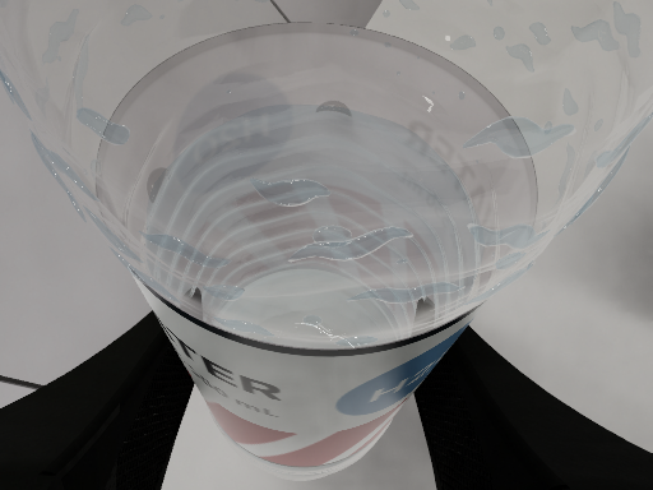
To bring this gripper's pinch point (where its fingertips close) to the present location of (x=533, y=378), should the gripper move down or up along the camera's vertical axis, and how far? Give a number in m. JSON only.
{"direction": "down", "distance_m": 0.049}

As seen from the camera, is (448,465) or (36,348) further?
(36,348)

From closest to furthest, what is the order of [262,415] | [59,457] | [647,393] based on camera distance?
[59,457] → [262,415] → [647,393]

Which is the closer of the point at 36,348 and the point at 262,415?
the point at 262,415

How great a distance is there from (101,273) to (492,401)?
38.3 cm

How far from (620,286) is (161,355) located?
0.752 feet

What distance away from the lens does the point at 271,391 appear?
0.213ft

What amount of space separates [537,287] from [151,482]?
223 millimetres

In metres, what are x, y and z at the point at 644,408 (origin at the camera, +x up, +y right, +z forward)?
(-0.073, 0.142, 0.204)

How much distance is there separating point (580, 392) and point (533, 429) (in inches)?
7.13

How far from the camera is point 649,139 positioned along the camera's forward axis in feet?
0.837

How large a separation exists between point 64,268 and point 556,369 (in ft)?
1.179

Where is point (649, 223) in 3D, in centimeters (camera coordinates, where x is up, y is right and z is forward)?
(1.1, 16.8, 23.6)

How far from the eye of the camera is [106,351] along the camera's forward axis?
0.088 meters

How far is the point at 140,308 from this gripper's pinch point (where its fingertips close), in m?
0.342

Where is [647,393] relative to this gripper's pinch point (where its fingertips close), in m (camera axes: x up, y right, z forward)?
(-0.047, 0.150, 0.080)

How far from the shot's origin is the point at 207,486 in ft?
1.052

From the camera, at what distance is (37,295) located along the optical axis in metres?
0.359

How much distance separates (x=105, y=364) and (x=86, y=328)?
35.2 cm

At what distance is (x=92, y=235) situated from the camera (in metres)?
0.379

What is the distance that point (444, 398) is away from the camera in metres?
0.099

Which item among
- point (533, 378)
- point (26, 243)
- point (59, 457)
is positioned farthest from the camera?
point (26, 243)

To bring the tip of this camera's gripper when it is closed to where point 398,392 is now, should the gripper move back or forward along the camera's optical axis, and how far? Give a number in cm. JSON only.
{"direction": "back", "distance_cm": 4.9}

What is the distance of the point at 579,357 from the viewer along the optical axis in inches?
8.94

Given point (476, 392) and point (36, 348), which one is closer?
point (476, 392)

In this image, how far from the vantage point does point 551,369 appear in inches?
9.13

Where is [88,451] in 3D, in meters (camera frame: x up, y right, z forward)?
(-0.028, -0.033, 0.063)
